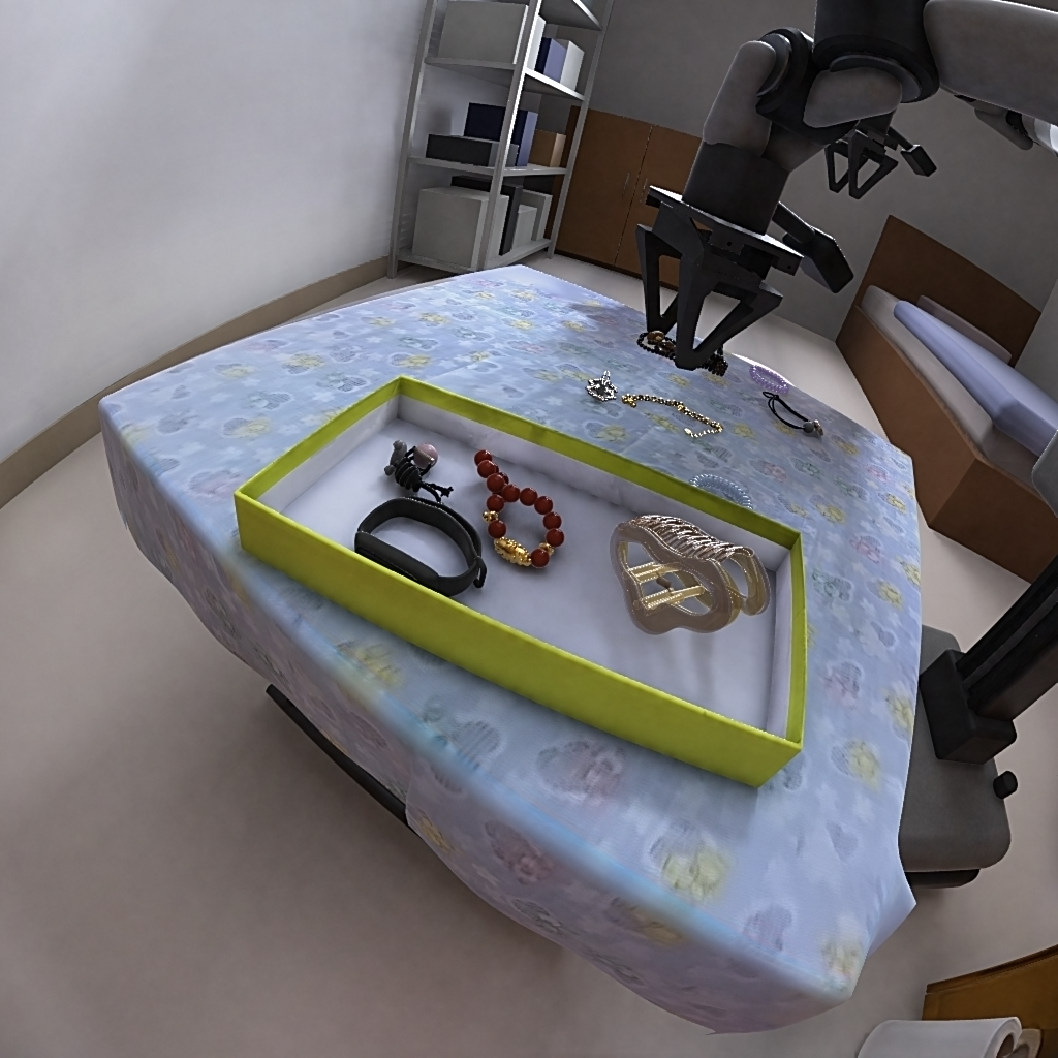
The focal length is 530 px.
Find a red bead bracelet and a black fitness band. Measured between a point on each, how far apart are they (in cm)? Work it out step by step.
Red bead bracelet: at (553, 524), depth: about 28.8 cm
Black fitness band: at (436, 519), depth: about 28.5 cm
Gap across the image: about 6.3 cm
Depth gap = 28.8 - 28.5 = 0.3 cm
Straight-line distance = sqrt(gap across the image^2 + depth gap^2) = sqrt(6.3^2 + 0.3^2) = 6.3 cm
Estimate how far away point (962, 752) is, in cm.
55.1
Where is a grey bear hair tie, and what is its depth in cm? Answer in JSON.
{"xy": [406, 472], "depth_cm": 29.8}
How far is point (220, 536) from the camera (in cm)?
25.6
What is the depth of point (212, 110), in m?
0.86
